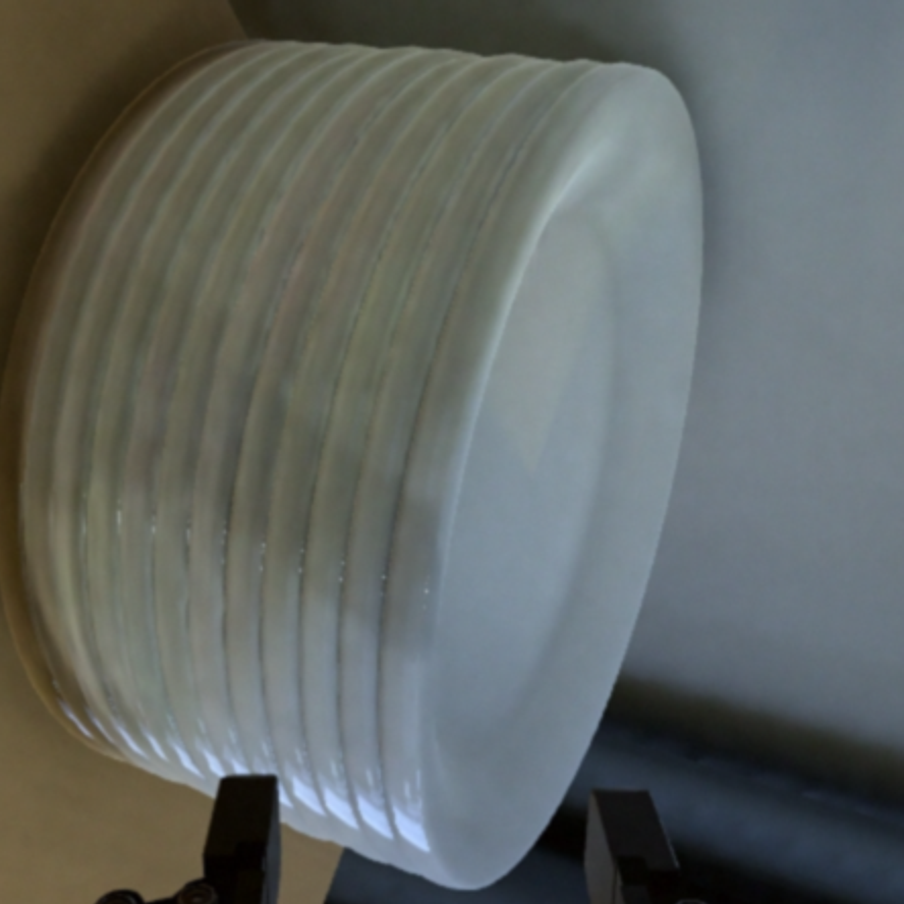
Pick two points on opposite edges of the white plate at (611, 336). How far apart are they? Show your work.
Physical size ≈ 17.9 cm
Edge pixels: (444, 885), (633, 65)
Apparent size = √((633 - 444)² + (885 - 65)²) = 841 px
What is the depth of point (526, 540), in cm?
31.2
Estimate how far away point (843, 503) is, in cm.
48.9
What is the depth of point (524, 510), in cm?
30.4
